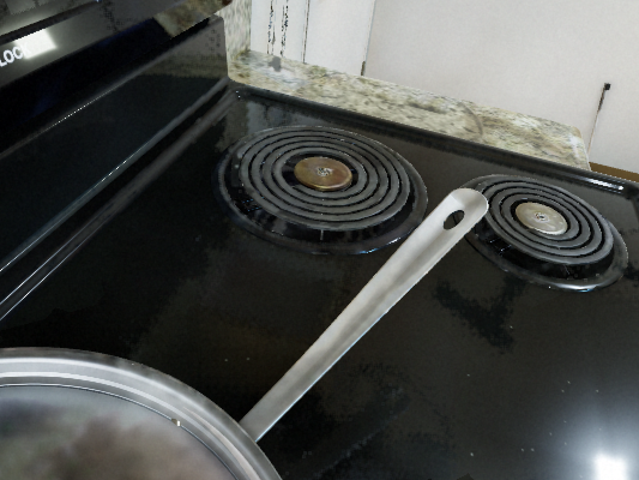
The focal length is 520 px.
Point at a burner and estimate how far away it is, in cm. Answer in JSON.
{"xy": [311, 175], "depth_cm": 54.3}
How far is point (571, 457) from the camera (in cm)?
34.7
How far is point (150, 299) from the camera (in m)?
0.400
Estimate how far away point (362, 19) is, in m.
2.080
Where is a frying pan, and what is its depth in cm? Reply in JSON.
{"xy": [371, 309], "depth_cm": 31.2}
